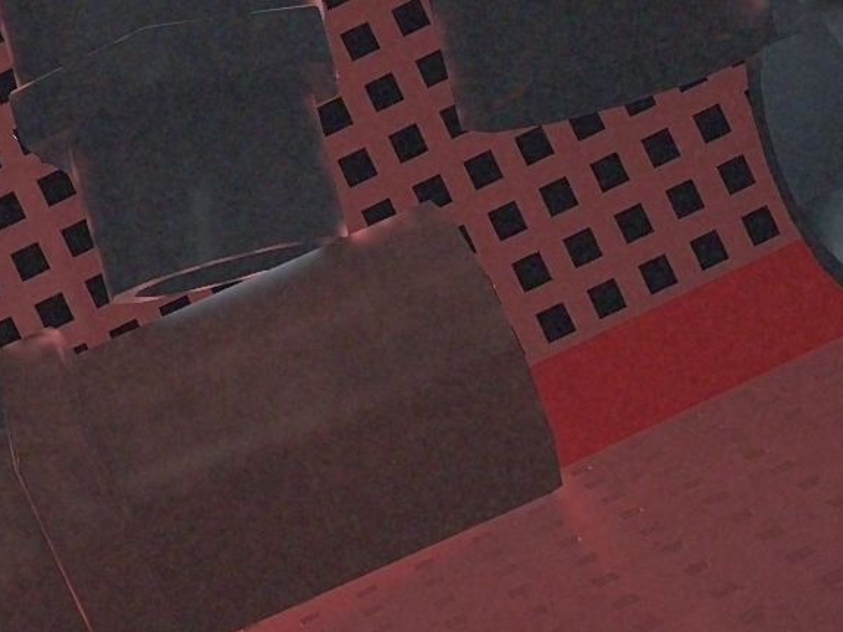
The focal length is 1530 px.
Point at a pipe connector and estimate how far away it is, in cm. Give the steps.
Position in the image: (146, 471)
Edge pixels: (134, 329), (262, 619)
Size in pixels = √((262 − 134)² + (619 − 329)²) = 317 px
Real size ≈ 3.8 cm
Depth = focal length × real size / size in pixels = 1530 × 3.8 / 317 = 18.3 cm
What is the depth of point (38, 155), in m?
0.19
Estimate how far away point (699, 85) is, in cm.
21.0
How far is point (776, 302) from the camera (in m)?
0.21
